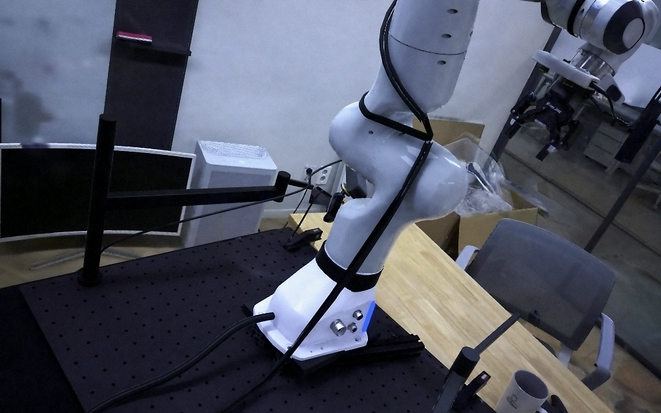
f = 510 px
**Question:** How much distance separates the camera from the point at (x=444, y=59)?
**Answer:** 0.66 meters

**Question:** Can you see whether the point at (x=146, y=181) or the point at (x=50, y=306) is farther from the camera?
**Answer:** the point at (x=146, y=181)

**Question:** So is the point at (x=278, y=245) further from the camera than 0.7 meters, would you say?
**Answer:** yes

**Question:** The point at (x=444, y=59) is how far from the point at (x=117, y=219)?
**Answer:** 1.93 meters

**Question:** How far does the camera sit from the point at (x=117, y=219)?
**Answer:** 2.25 meters

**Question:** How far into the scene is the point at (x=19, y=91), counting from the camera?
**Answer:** 1.99 meters

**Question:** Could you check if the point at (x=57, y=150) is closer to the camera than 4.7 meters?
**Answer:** yes

